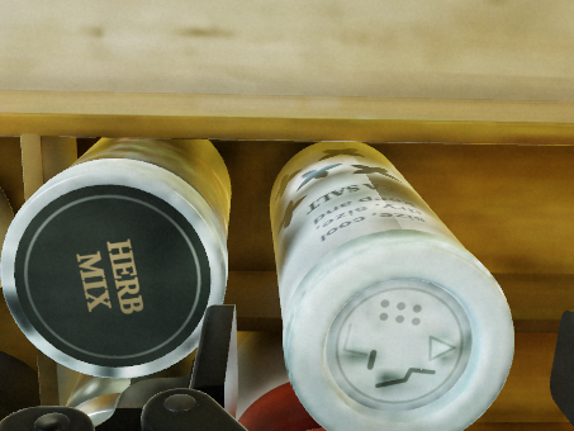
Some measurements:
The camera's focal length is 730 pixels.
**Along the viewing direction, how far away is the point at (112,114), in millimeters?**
approximately 207 mm

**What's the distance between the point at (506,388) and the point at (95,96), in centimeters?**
approximately 19.0 cm

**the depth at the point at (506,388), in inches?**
approximately 11.4 in

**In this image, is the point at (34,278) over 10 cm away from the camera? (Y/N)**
Y

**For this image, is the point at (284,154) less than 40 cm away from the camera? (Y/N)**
Y

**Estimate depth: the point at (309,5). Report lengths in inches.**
approximately 9.8 in

